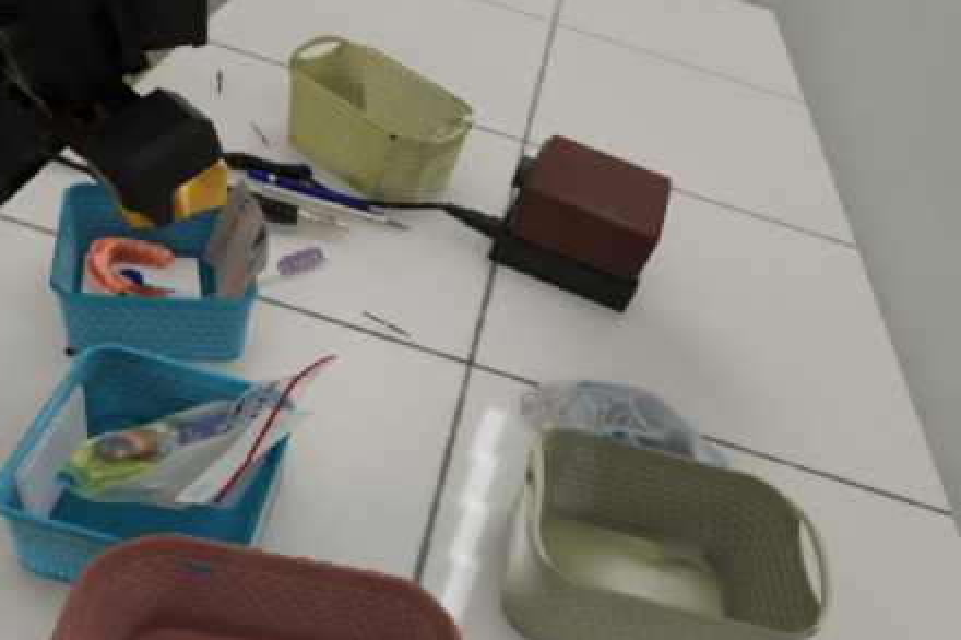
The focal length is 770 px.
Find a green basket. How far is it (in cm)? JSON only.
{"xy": [339, 121], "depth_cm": 78.7}
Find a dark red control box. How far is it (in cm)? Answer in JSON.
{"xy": [562, 215], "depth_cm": 73.6}
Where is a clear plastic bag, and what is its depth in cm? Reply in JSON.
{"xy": [217, 457], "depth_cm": 40.9}
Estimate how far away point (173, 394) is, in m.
0.542
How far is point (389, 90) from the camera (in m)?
0.877
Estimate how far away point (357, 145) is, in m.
0.788
